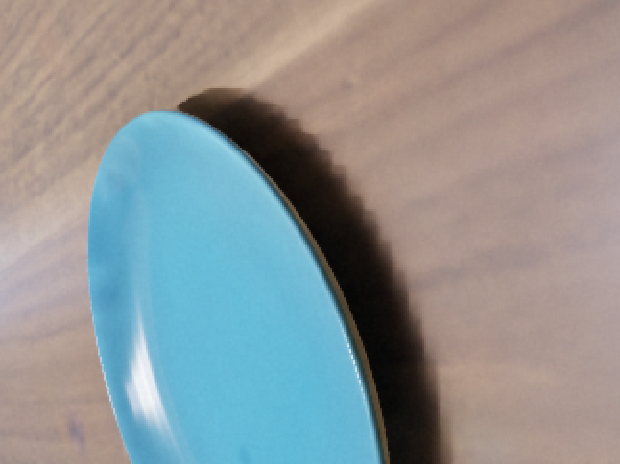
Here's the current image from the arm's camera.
Operator: What's the z-distance of point (549, 263) from the camera? Report lengths in cm. Just the number.
Robot: 16
Operator: What's the z-distance of point (553, 336) from the camera? Report lengths in cm. Just the number.
Robot: 16
Operator: What's the z-distance of point (476, 46) from the camera? Report lengths in cm. Just the number.
Robot: 16
Operator: What's the z-distance of point (79, 231) from the camera? Report lengths in cm. Just the number.
Robot: 28
Operator: What's the z-distance of point (538, 137) from the camera? Report lengths in cm. Just the number.
Robot: 15
Operator: What's the z-distance of point (444, 185) from the camera? Report lengths in cm. Just the number.
Robot: 17
Operator: Point (413, 351) is how far from point (79, 231)? Report lengths in cm. Just the number.
Robot: 12
